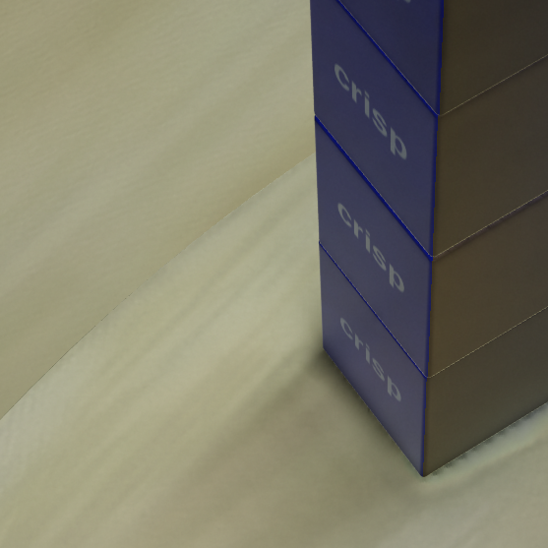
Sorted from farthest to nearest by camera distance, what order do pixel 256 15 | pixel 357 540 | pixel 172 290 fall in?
pixel 256 15 > pixel 172 290 > pixel 357 540

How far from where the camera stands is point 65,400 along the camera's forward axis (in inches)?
24.88

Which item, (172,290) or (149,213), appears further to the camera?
(149,213)

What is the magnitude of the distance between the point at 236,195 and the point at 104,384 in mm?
217

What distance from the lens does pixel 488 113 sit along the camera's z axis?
486mm

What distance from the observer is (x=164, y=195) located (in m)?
0.842

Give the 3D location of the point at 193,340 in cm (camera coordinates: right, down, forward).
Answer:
(-2.1, 1.8, 64.0)

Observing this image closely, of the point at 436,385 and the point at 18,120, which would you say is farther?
the point at 18,120

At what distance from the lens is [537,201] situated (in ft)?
1.737

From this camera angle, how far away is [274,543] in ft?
1.997

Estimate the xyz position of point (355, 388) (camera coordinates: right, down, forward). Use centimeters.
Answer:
(2.1, 3.0, 62.7)

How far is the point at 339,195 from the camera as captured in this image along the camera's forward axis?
555 millimetres

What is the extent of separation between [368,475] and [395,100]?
0.503ft

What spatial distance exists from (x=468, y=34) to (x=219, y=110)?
0.408 metres

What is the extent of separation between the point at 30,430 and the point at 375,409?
0.090m

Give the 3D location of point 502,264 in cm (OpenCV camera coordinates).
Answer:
(5.1, -0.2, 54.3)

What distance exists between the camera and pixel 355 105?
51.4cm

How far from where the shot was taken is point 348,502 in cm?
61.4

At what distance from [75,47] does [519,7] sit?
435 millimetres

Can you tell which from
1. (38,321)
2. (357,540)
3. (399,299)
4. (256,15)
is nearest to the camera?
(399,299)

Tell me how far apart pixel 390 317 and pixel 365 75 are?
0.285ft

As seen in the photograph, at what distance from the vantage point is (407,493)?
61.5 centimetres
